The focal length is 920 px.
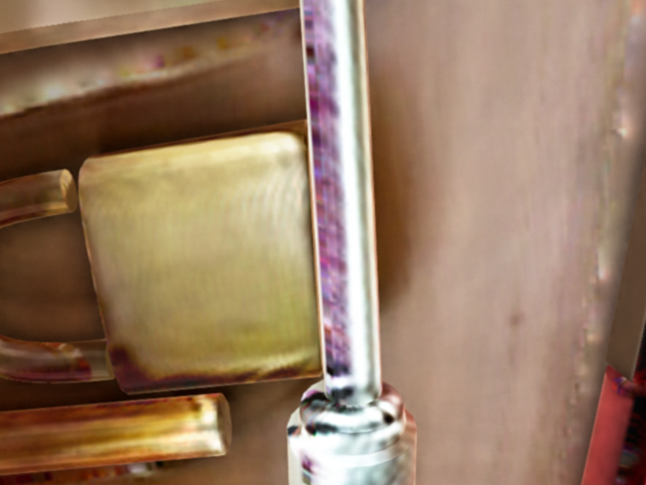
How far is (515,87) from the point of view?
0.128 meters

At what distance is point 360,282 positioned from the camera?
86 mm

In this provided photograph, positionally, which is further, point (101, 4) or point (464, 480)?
point (464, 480)

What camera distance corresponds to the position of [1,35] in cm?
10.5

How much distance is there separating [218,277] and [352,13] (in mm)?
54

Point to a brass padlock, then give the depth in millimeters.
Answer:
(209, 265), 123 millimeters

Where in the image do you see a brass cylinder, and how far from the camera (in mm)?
[165, 420], 138 mm

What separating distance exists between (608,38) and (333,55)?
0.061m

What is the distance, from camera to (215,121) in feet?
0.427

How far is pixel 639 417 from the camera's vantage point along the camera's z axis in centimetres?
12.9

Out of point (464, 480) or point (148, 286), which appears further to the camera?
point (464, 480)

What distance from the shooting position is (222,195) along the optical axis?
121 mm

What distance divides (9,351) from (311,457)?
0.063 m

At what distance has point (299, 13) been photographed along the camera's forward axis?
0.408 feet

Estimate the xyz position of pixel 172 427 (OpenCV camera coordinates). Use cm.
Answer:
(-2.3, 2.8, 13.8)

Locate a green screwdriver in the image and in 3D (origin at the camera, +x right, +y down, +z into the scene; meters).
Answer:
(360, 458), at (0.004, 0.021, 0.088)

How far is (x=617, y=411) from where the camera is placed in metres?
0.130

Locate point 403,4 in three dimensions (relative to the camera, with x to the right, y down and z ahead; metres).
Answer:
(0.011, -0.032, 0.124)

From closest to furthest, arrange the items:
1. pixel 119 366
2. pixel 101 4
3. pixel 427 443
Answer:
pixel 101 4, pixel 119 366, pixel 427 443
